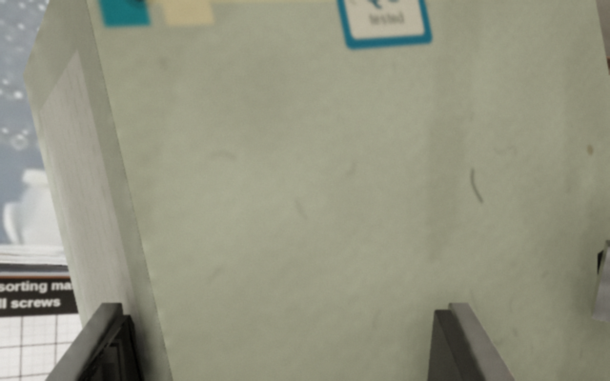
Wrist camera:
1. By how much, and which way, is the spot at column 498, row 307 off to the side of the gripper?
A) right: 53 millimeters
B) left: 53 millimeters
A)
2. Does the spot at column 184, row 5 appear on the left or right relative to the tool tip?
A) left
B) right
A)
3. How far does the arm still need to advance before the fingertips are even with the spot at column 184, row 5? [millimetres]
15 millimeters
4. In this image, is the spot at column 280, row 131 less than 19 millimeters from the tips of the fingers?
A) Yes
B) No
B)
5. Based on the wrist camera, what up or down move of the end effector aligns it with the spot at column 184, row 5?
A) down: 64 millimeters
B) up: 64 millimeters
B)
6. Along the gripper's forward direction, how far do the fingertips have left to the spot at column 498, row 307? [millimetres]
29 millimeters
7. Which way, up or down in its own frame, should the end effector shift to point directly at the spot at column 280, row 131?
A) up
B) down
A)
